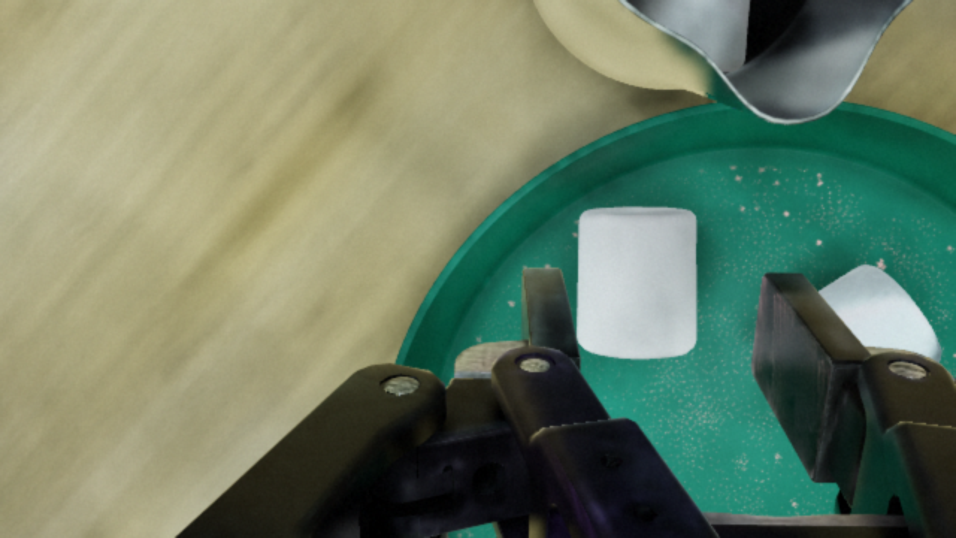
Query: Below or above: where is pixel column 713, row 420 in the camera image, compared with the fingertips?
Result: below
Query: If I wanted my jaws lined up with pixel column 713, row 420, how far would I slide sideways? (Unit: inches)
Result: 1.0 inches right
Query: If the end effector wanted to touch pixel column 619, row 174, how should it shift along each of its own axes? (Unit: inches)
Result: 0.0 inches left; 0.5 inches up; 2.2 inches forward
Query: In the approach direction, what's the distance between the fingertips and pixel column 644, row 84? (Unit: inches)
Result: about 2.1 inches
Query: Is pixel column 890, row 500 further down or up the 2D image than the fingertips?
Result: down
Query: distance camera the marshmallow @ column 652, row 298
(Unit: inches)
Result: about 7.7 inches
